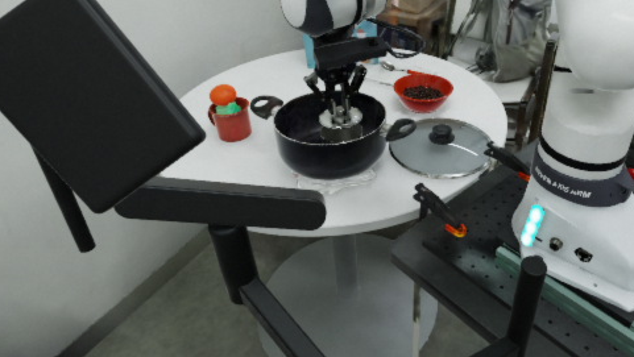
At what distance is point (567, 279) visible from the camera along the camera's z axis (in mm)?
555

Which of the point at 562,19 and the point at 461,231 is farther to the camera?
the point at 461,231

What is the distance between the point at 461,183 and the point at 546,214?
35.7cm

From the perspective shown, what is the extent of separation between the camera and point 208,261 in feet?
6.189

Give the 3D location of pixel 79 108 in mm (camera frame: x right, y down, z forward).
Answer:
(-133, -45, 295)

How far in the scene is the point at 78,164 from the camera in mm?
304

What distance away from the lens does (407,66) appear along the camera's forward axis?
136.5 cm

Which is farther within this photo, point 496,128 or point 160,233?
point 160,233

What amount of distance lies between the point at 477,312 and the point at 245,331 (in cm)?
114.6

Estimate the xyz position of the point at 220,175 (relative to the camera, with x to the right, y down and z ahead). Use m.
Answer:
(-0.188, -0.016, 1.037)

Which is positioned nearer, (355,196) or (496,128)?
(355,196)

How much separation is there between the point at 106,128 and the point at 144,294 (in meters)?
1.588

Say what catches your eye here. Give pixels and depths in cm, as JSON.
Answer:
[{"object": "backpack", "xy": [522, 49], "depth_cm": 147.2}]

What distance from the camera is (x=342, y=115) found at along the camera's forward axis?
0.949 m

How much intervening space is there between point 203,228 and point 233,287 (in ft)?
4.936

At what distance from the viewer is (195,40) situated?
159.8 cm

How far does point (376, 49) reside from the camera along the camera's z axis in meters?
0.778

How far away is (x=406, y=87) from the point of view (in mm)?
1212
